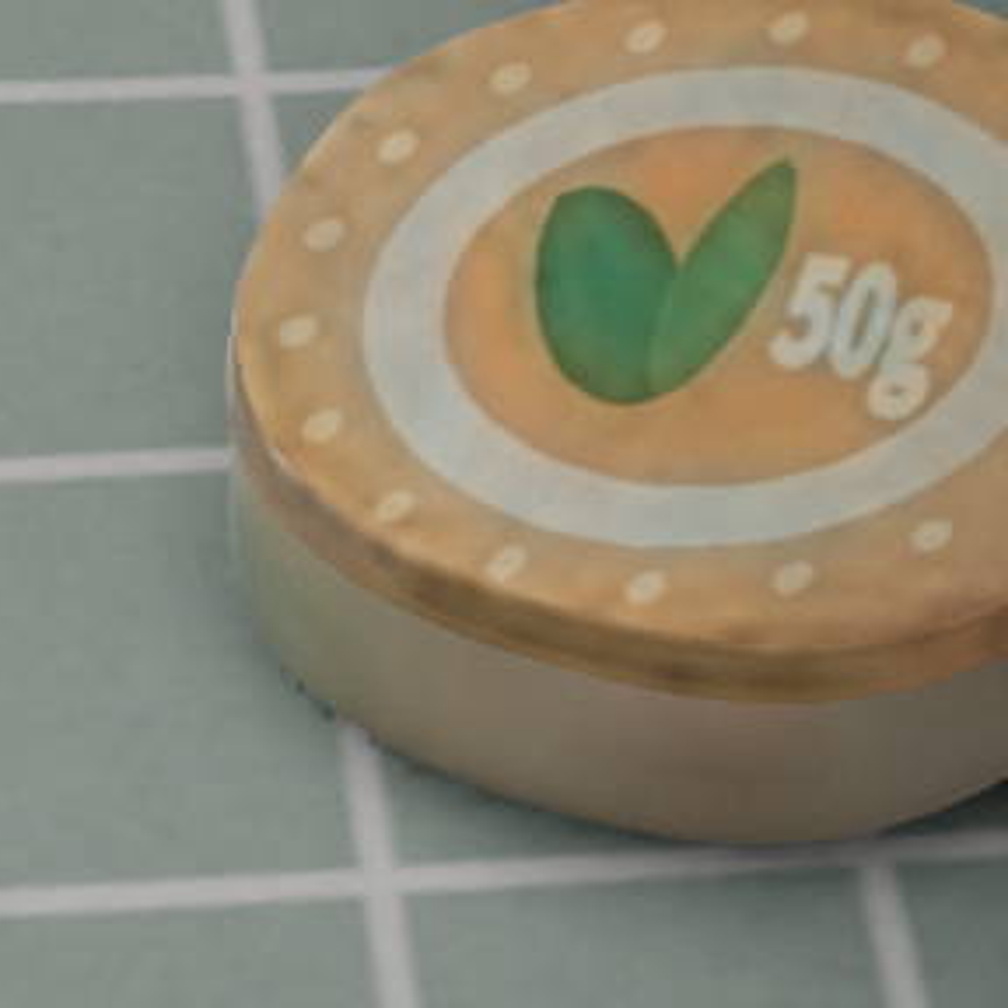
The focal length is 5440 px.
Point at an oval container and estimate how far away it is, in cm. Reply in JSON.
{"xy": [467, 705], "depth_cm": 42.1}
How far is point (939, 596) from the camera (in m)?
0.408
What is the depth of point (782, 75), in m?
0.451
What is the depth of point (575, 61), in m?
0.453
